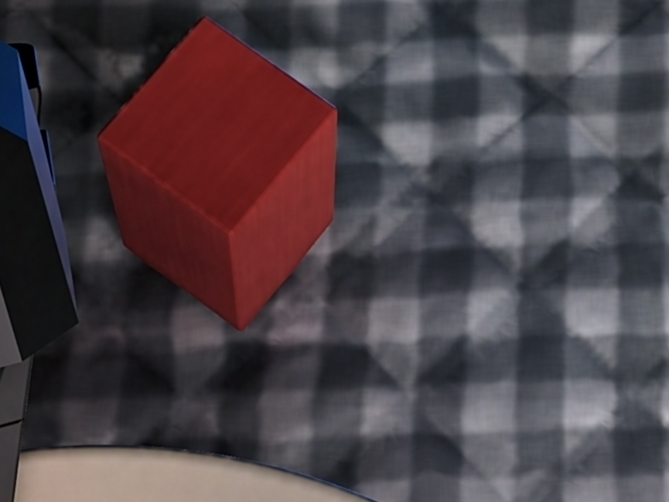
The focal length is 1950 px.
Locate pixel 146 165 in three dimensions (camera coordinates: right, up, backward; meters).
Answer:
(-0.034, 0.015, -0.355)

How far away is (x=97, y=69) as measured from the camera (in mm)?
425

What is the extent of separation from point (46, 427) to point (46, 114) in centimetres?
7.0

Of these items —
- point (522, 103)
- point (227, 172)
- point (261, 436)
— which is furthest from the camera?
point (522, 103)

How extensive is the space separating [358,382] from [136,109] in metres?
0.079

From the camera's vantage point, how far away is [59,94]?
0.422m

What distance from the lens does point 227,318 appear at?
0.401 m

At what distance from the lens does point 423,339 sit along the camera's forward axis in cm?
40.3

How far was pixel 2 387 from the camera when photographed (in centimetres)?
25.8

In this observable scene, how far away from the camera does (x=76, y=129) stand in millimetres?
420

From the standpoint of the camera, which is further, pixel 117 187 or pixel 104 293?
pixel 104 293

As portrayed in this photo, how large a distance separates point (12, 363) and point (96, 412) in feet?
0.730

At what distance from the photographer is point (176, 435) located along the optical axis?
0.396m

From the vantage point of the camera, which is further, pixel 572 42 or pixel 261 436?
pixel 572 42

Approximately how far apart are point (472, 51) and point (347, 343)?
72 millimetres

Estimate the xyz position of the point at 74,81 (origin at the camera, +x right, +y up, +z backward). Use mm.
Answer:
(-56, 37, -423)

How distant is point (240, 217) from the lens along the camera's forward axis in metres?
0.352
